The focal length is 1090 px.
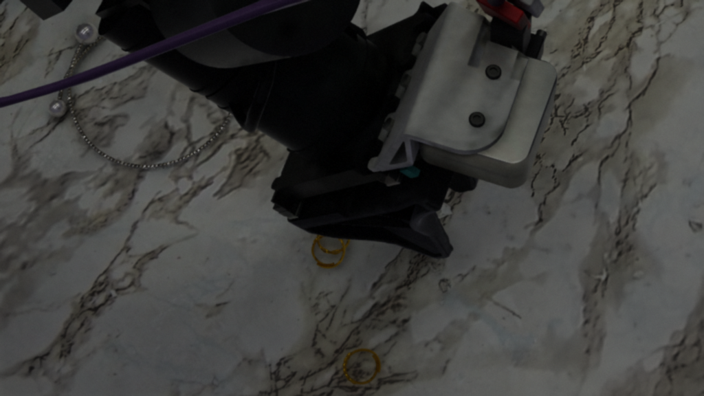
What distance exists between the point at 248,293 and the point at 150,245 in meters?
0.066

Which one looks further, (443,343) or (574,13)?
(574,13)

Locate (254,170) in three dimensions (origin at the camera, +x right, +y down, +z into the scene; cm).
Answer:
(-5.7, -1.6, 62.9)

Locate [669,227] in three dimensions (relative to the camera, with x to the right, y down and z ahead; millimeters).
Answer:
(170, 16, 583)

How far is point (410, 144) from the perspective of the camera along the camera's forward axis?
1.268ft

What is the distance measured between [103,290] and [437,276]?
0.616 ft

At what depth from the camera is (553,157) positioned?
60.7 cm

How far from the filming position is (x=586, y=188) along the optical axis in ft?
1.961

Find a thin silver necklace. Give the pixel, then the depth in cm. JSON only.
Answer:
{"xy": [89, 143], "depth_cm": 64.7}

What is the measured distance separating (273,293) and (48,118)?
0.184 meters

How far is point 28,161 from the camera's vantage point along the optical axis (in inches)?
25.62

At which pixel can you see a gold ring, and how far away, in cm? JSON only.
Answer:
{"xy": [353, 380], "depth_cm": 57.0}

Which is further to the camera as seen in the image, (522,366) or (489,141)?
(522,366)

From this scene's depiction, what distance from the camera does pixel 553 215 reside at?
1.949 ft

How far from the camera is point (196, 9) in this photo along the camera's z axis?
34.6cm

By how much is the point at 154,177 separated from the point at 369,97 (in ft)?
0.758

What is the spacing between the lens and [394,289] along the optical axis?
590 mm

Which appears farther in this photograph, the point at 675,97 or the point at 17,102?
the point at 675,97

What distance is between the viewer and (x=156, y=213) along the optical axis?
2.054 ft
